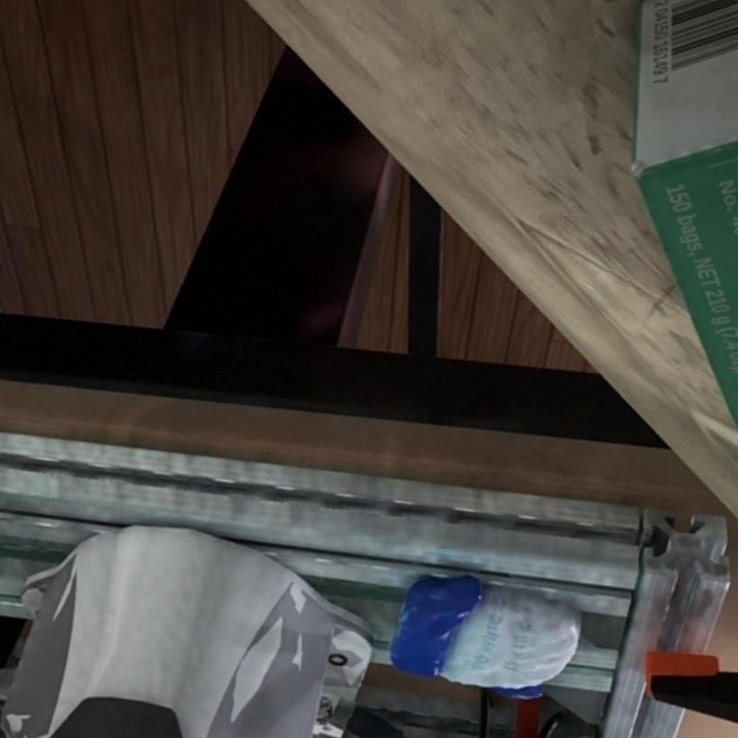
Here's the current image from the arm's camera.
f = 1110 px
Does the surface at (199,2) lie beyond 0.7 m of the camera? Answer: Yes
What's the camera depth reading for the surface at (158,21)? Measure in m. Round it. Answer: ~1.33 m
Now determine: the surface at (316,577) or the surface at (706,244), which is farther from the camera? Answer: The surface at (316,577)
